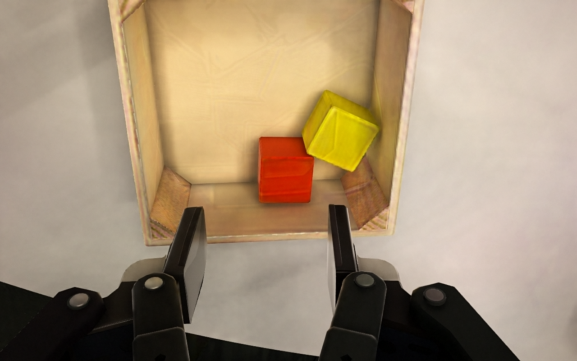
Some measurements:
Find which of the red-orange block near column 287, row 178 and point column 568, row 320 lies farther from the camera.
Point column 568, row 320

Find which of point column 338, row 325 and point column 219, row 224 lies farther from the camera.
Point column 219, row 224

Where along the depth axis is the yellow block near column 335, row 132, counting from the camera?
10.8 inches

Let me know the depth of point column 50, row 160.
12.0 inches

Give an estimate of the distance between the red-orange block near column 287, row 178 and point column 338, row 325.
6.5 inches

